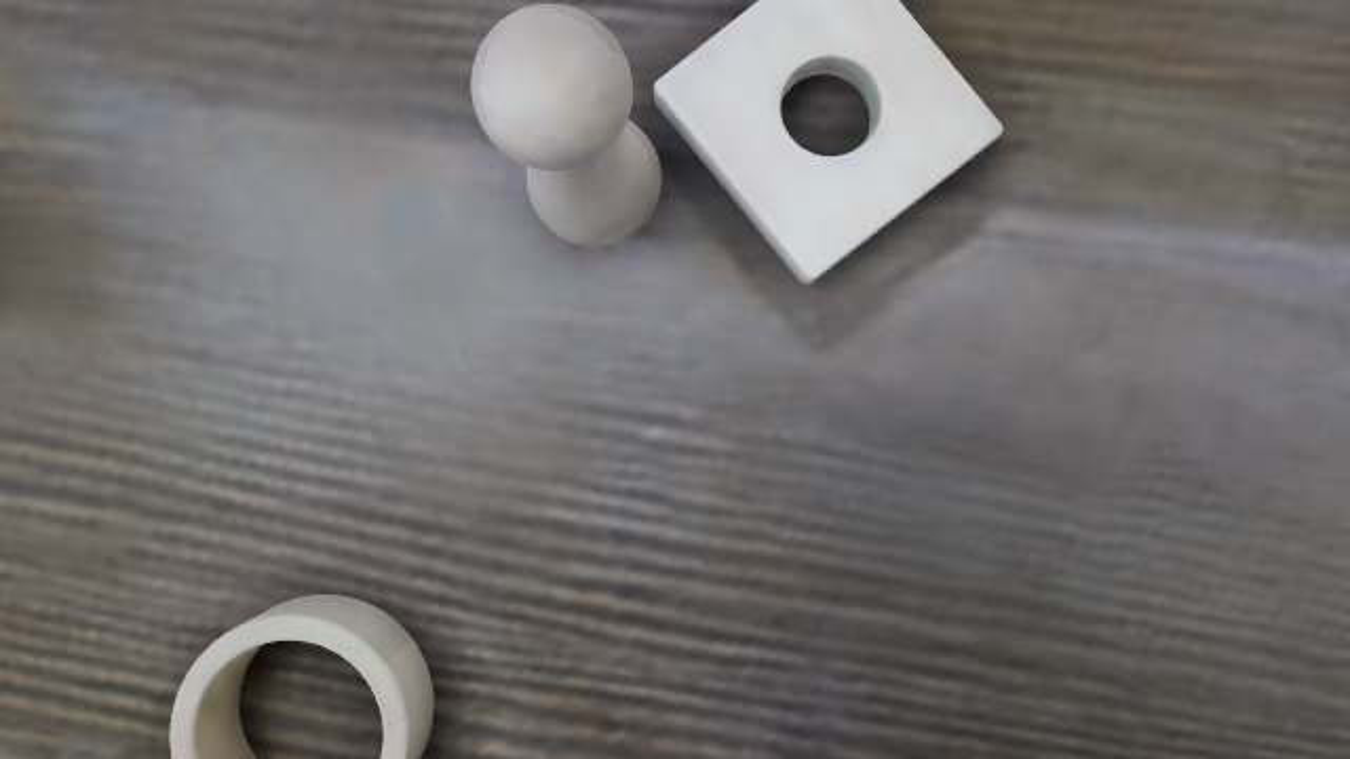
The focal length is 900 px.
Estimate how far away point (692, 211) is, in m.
0.166
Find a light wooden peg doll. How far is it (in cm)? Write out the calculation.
Position in the image: (564, 93)
Edge pixels: (497, 149), (630, 105)
Apparent span = sqrt((630 - 497)^2 + (149 - 105)^2) = 140 px
True span ≈ 1.8 cm
Distance = focal length * true span / apparent span = 900 * 1.8 / 140 = 11.6 cm
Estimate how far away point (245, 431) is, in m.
0.167
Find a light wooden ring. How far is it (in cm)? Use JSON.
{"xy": [389, 648], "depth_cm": 15.5}
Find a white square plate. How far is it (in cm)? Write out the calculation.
Position in the image: (931, 104)
Edge pixels: (745, 10), (904, 210)
Apparent span = sqrt((904 - 745)^2 + (210 - 10)^2) = 256 px
True span ≈ 4.4 cm
Distance = focal length * true span / apparent span = 900 * 4.4 / 256 = 15.5 cm
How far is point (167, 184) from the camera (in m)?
0.168
